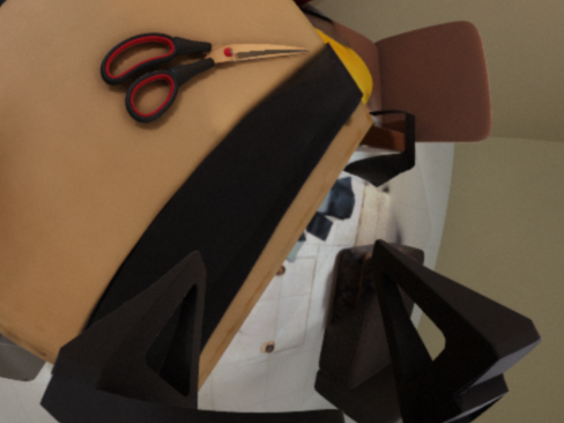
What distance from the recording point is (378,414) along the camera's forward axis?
1261 mm

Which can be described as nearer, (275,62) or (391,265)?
(391,265)

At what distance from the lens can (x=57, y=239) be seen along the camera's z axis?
0.164 m

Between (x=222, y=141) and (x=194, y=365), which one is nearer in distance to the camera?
(x=194, y=365)

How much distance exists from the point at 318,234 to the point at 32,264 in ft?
4.967

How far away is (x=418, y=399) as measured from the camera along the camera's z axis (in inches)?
2.51

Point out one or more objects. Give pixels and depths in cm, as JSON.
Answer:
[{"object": "scissors", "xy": [220, 53], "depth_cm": 21.9}, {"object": "fabric strip", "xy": [276, 153], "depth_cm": 27.8}, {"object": "black scrap", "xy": [316, 228], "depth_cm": 157.4}]

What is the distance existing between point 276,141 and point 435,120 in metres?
0.840

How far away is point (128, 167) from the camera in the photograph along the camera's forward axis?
0.197 meters

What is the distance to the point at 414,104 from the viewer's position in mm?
882

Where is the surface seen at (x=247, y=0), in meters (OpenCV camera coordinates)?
(-0.043, -0.241, 0.228)

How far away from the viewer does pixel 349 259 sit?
1.617m

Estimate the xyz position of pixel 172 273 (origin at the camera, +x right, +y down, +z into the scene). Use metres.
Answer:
(-0.041, 0.022, 0.089)

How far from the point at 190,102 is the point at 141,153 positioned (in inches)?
2.54

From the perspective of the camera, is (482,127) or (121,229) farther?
(482,127)

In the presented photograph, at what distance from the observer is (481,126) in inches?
26.65

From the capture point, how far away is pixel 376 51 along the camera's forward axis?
954 millimetres

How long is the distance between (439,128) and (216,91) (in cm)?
89.2
